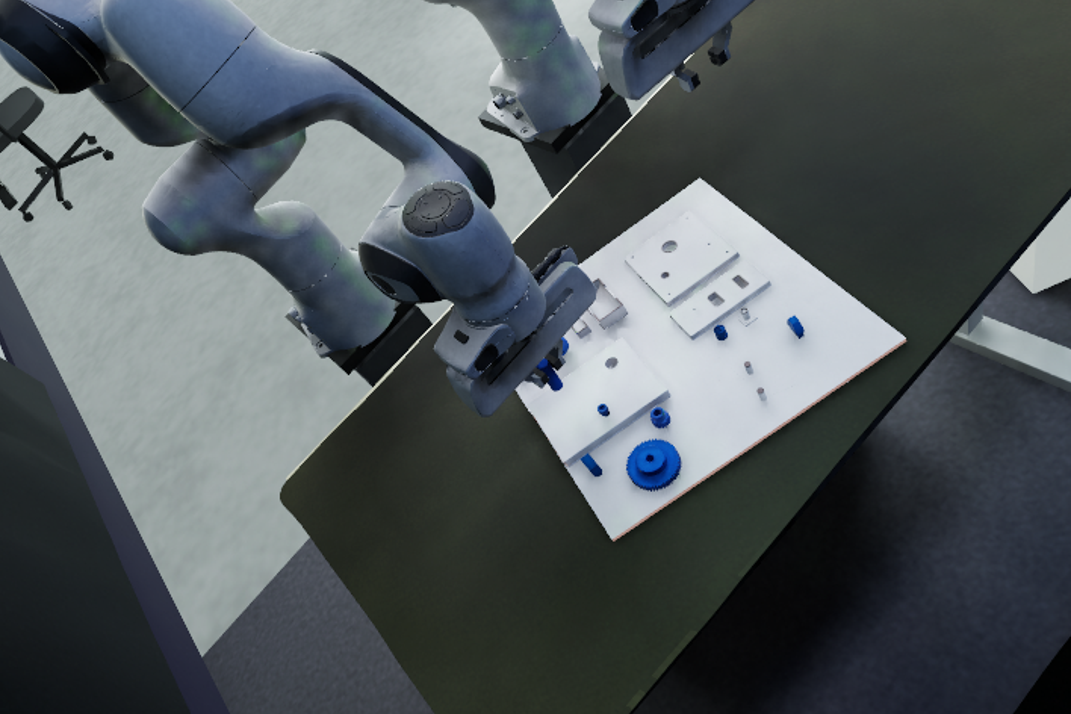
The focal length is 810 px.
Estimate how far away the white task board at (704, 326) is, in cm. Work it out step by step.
Physical size ≈ 38.3 cm
Endpoints: (546, 436), (804, 258)
Size in the image = √((804 − 546)² + (436 − 258)²) = 313 px
Depth = focal length × physical size / size in the image = 810 × 38.3 / 313 = 99.1 cm
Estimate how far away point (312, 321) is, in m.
1.239
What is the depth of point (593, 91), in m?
1.322
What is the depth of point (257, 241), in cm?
109.3
